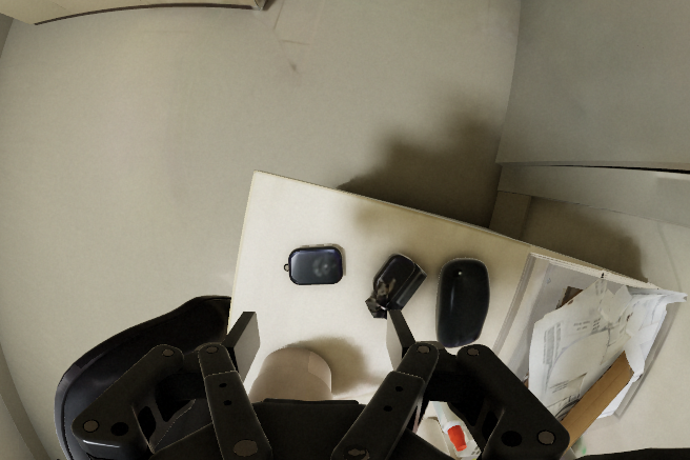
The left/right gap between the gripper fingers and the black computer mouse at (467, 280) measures 14 centimetres to the right.
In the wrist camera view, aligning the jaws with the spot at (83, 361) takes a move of 22 centimetres to the left and 8 centimetres down.
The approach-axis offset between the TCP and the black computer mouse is 13 centimetres.
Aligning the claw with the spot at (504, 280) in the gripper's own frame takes 21 centimetres to the right and 4 centimetres down.
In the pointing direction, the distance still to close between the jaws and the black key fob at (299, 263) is 14 centimetres.
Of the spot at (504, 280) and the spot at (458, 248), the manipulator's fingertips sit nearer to the spot at (458, 248).
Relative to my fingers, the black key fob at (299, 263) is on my left.
